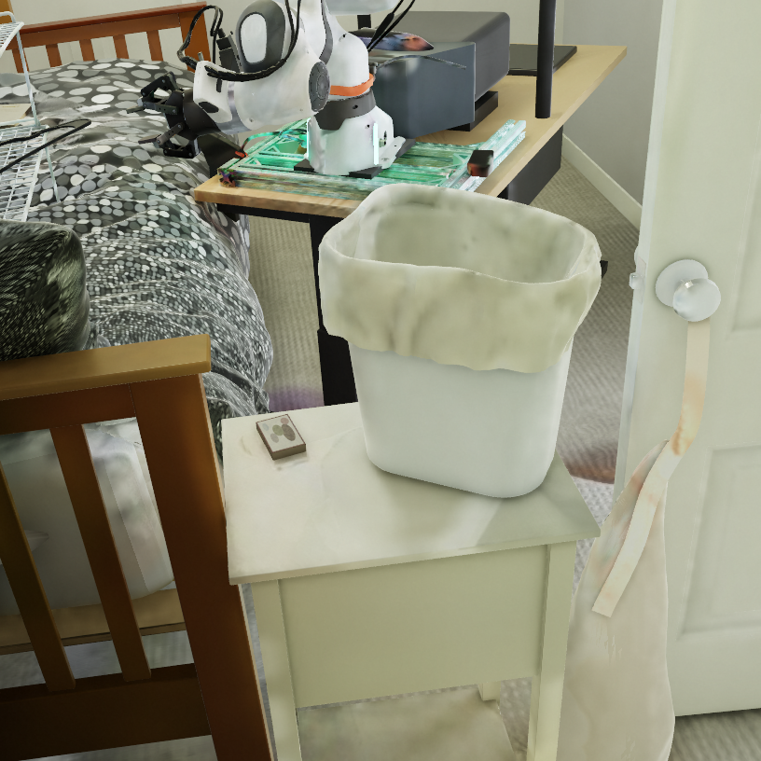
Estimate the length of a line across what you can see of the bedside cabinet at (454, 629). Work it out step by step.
Real size: about 36.3 cm
Opposite edges: (257, 629), (568, 629)
Size in pixels = 568 - 257 = 311 px
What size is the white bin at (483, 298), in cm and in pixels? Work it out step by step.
Real size: about 33.2 cm
Opposite edges: (407, 476), (477, 193)
Size in pixels = sqrt((477 - 407)^2 + (476 - 193)^2) = 292 px
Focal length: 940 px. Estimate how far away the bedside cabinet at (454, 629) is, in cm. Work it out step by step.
Depth = focal length * real size / size in pixels = 940 * 36.3 / 311 = 109.7 cm
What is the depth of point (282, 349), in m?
2.735
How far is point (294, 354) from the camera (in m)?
2.702
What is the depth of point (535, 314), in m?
0.890
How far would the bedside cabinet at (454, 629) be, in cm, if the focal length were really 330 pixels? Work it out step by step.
Depth = focal length * real size / size in pixels = 330 * 36.3 / 311 = 38.5 cm
